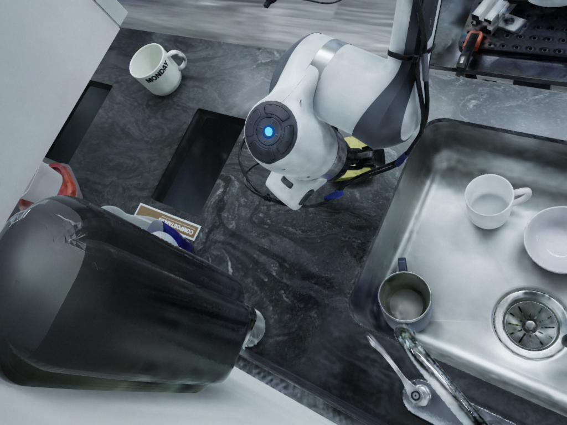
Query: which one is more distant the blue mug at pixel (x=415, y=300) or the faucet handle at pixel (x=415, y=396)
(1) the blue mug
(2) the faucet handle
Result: (1)
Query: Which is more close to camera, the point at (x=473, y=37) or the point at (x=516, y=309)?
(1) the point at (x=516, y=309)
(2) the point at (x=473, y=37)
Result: (1)
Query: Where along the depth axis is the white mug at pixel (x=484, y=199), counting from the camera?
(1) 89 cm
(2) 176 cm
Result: (1)
